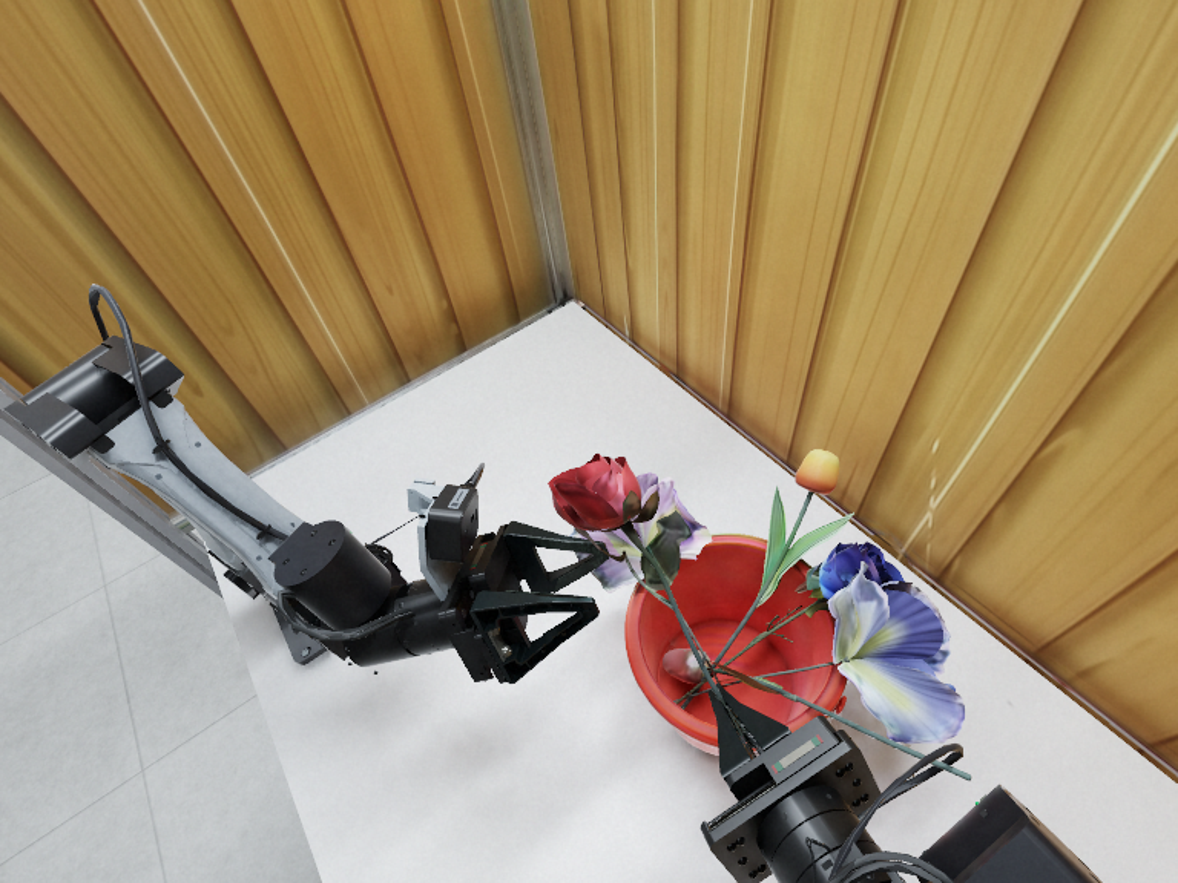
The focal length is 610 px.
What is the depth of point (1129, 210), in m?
0.388
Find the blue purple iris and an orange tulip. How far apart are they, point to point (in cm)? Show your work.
Blue purple iris: pixel (881, 623), depth: about 45.7 cm
Orange tulip: pixel (822, 471), depth: about 55.0 cm
Offset in the image plane: about 10.9 cm
Depth offset = 55.0 - 45.7 = 9.3 cm
Distance = sqrt(offset in the image plane^2 + depth offset^2) = sqrt(10.9^2 + 9.3^2) = 14.3 cm
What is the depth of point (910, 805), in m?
0.584
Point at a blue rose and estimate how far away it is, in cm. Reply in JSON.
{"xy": [819, 580], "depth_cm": 53.1}
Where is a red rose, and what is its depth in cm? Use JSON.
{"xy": [589, 486], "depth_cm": 37.7}
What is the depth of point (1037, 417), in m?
0.513
